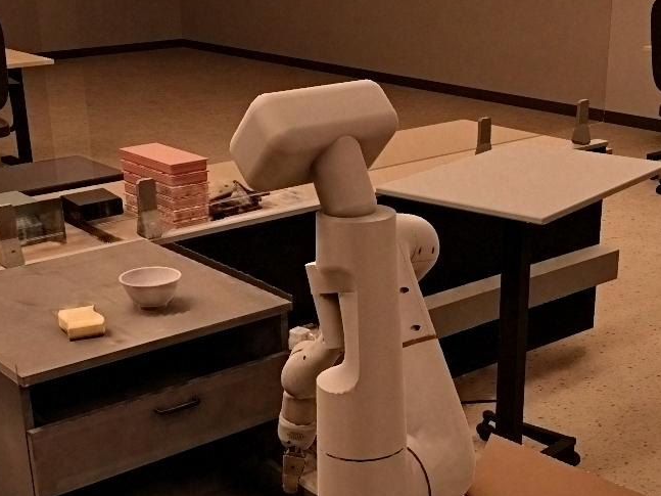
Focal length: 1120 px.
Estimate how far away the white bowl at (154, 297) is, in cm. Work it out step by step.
Actual size ≈ 10.8 cm
Edges: (123, 288), (176, 288)
Size in the image = 176 - 123 = 53 px
Depth = focal length × actual size / size in the image = 1120 × 10.8 / 53 = 228.2 cm
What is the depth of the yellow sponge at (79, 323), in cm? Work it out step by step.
Actual size ≈ 9.4 cm
Edges: (60, 326), (104, 320)
Size in the image = √((104 - 60)² + (326 - 320)²) = 44 px
Depth = focal length × actual size / size in the image = 1120 × 9.4 / 44 = 239.3 cm
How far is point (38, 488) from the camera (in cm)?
211.9
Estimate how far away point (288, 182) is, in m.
1.61
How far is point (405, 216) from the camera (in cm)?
193.8
